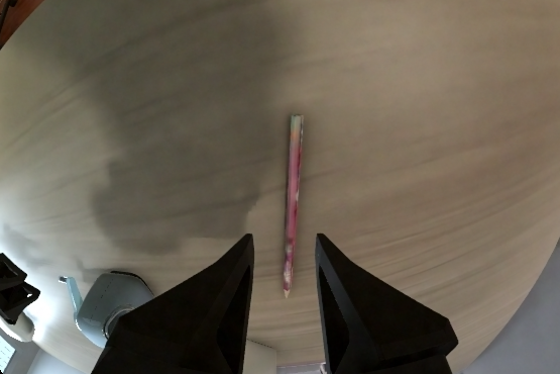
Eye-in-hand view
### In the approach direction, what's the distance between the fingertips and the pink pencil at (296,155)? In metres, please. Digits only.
0.062

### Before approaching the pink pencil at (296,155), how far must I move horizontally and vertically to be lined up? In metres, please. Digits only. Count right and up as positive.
(0.007, 0.020)

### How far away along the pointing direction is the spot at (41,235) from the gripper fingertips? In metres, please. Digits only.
0.066

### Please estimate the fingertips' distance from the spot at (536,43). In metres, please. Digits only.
0.278

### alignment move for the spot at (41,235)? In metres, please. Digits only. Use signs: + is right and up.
(-0.341, -0.099)

